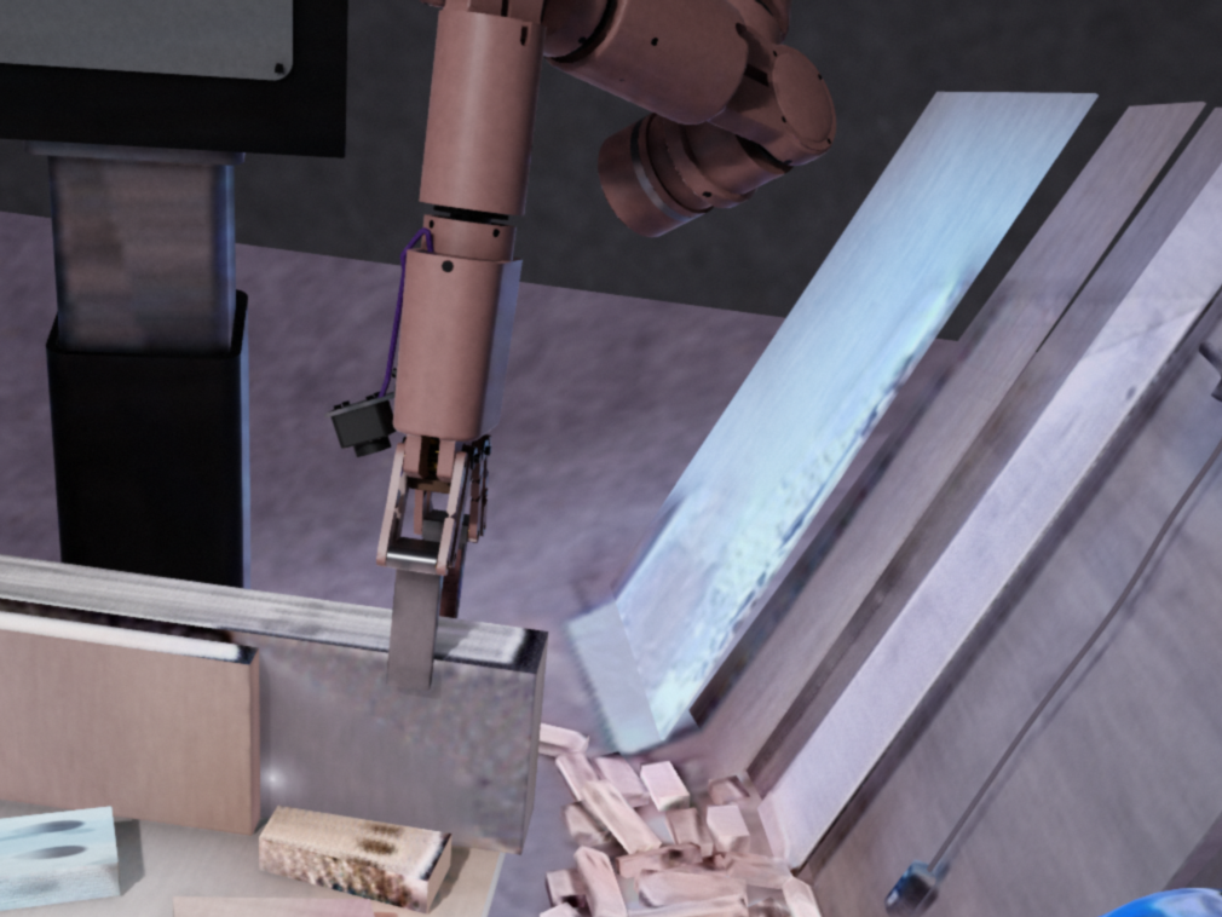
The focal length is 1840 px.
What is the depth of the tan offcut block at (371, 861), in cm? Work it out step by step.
True size ≈ 8.9 cm
Edge pixels: (258, 843), (445, 874)
Size in the image = √((445 − 258)² + (874 − 843)²) = 190 px
Distance = focal length × true size / size in the image = 1840 × 8.9 / 190 = 86.2 cm
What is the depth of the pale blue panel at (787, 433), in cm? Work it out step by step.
True size ≈ 96.3 cm
Edge pixels: (635, 661), (1018, 91)
Size in the image = √((1018 − 635)² + (661 − 91)²) = 687 px
Distance = focal length × true size / size in the image = 1840 × 96.3 / 687 = 257.9 cm
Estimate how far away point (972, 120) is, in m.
2.440
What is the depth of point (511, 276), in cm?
84.4
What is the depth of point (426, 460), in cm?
84.3
